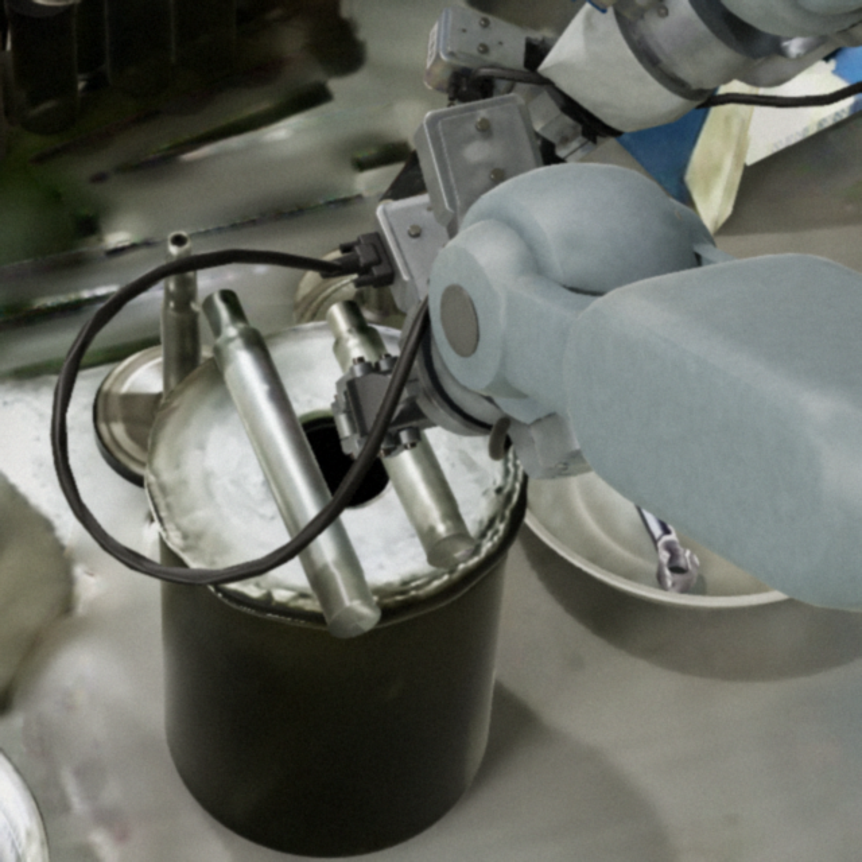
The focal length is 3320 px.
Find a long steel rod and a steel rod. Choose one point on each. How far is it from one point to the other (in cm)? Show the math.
Long steel rod: at (274, 408), depth ≈ 148.1 cm
Steel rod: at (447, 543), depth ≈ 144.5 cm
Difference in the image plane ≈ 9.7 cm
Depth difference = 148.1 − 144.5 = 3.6 cm
Distance = √(difference in the image plane² + depth difference²) = √(9.7² + 3.6²) = 10.3 cm
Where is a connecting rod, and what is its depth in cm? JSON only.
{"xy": [666, 578], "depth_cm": 170.8}
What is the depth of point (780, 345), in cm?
103.4
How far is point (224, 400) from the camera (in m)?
1.513
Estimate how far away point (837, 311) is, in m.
1.061
